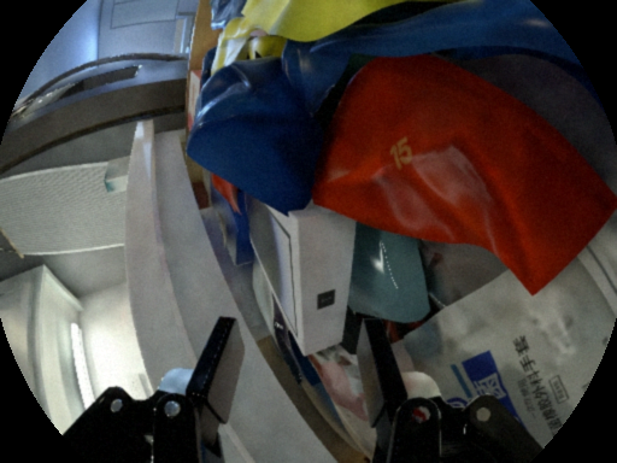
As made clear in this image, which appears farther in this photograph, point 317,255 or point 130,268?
point 130,268

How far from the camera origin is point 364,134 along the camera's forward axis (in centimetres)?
6.9

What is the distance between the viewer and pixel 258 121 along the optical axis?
68 millimetres

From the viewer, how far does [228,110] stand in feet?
0.217

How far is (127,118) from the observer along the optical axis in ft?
1.143

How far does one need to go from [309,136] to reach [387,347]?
0.080m

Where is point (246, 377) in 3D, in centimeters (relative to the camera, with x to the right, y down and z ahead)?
(-5.4, 12.7, 15.7)

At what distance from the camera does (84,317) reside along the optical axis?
513mm

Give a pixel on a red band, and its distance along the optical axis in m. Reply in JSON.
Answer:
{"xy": [425, 171], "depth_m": 0.054}

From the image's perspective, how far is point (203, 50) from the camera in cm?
28.5

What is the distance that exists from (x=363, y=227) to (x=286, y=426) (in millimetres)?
173

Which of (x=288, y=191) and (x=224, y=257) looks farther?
(x=224, y=257)

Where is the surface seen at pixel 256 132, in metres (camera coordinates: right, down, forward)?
(-0.018, -0.035, 0.071)

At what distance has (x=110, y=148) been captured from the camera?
1.154ft

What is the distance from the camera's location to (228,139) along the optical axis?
71 mm

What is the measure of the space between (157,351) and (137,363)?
0.732 metres

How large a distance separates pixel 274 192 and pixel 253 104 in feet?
0.120

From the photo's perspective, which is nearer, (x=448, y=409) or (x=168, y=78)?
(x=448, y=409)
